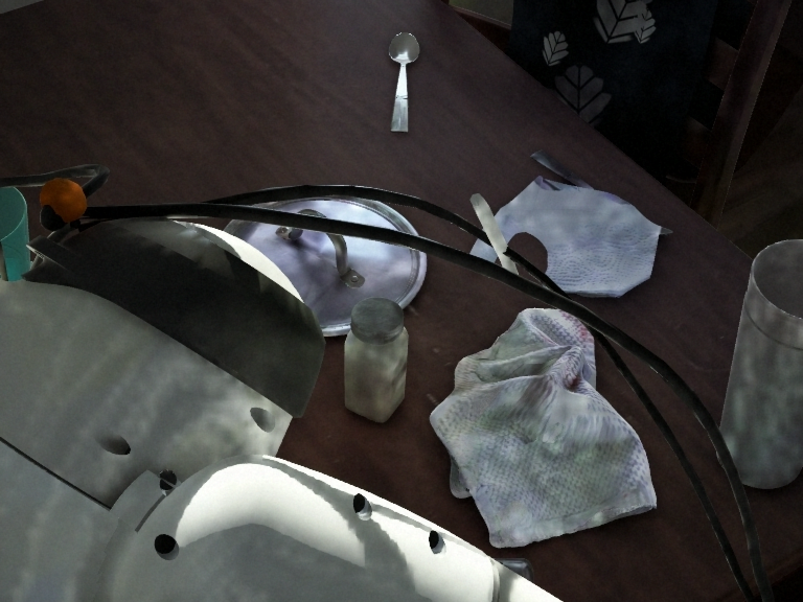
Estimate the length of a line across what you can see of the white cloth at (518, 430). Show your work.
Physical size ≈ 13.3 cm
Endpoints: (448, 451), (609, 403)
Apparent size = √((609 − 448)² + (451 − 403)²) = 168 px
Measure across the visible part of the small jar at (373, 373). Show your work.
Physical size ≈ 5.2 cm
Endpoints: (344, 372), (405, 375)
Apparent size = √((405 − 344)² + (375 − 372)²) = 61 px
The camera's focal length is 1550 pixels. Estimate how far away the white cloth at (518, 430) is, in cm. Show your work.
Distance = focal length × physical size ÷ apparent size = 1550 × 13.3 ÷ 168 = 122.7 cm
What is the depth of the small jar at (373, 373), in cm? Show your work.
Distance = focal length × physical size ÷ apparent size = 1550 × 5.2 ÷ 61 = 132.1 cm
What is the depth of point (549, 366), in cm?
127.0
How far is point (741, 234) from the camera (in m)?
2.602
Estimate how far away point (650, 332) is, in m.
1.366
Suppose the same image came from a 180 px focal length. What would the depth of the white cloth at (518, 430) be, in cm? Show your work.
Distance = focal length × physical size ÷ apparent size = 180 × 13.3 ÷ 168 = 14.2 cm
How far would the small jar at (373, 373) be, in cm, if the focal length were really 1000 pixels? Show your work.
Distance = focal length × physical size ÷ apparent size = 1000 × 5.2 ÷ 61 = 85.2 cm
